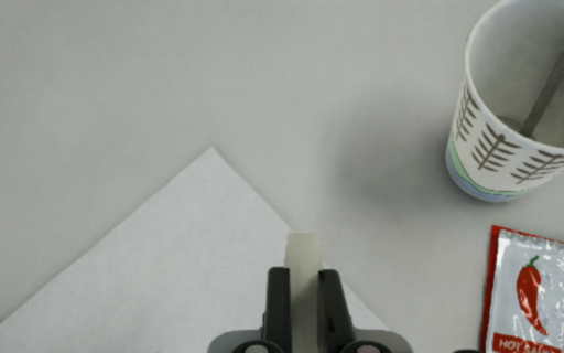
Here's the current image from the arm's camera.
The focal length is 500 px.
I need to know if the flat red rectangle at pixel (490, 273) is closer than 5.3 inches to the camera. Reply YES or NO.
NO
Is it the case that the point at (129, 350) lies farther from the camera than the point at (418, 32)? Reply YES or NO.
NO
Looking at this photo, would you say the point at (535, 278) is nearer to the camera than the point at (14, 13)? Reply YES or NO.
YES
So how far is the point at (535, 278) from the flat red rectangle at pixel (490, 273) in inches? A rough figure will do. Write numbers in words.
one inch
